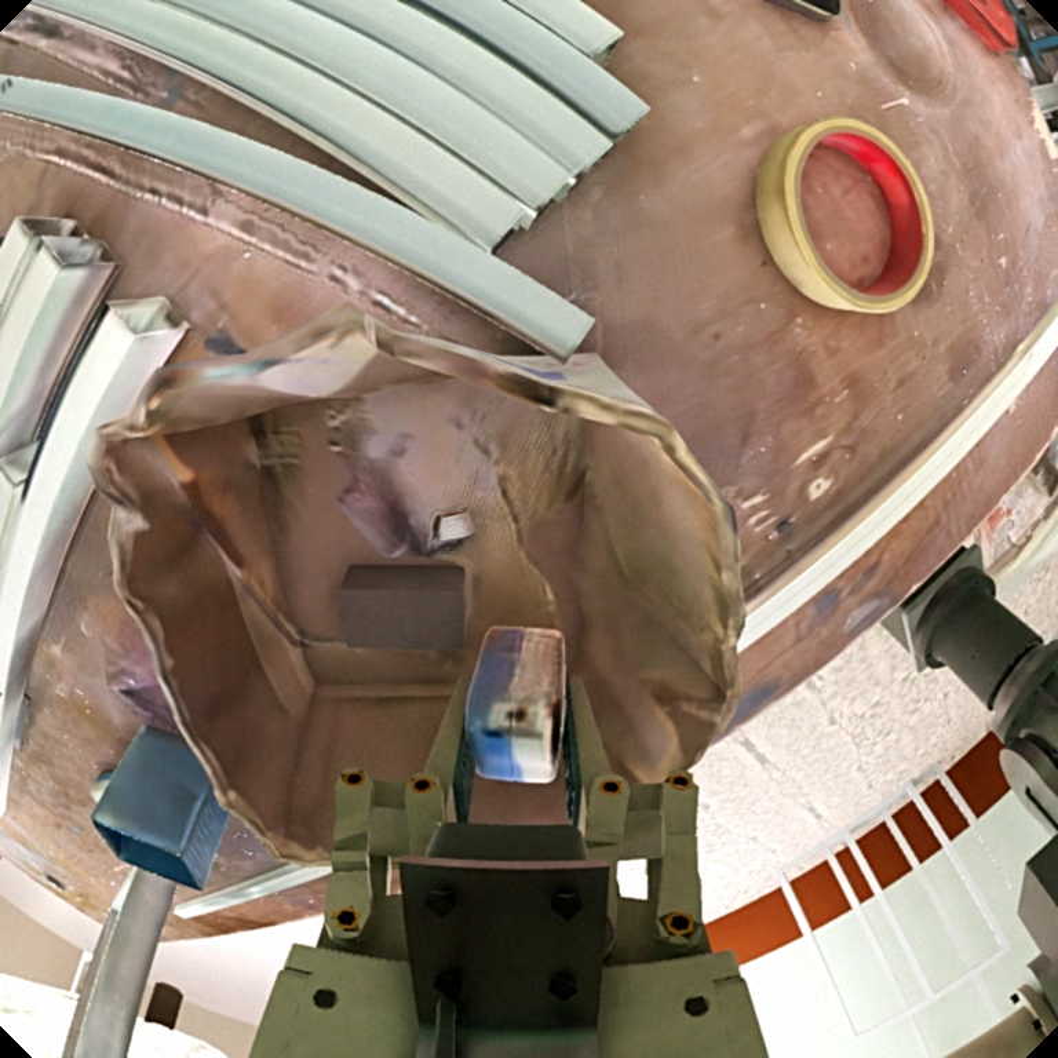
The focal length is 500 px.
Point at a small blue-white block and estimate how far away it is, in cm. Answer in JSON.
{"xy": [500, 711], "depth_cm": 13.6}
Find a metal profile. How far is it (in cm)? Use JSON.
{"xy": [517, 316], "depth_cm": 15.1}
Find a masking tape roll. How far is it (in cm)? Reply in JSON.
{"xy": [903, 255], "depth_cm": 17.0}
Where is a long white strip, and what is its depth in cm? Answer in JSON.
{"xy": [766, 617], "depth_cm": 25.0}
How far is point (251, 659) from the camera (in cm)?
18.3
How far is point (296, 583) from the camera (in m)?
0.226
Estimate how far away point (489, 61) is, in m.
0.111
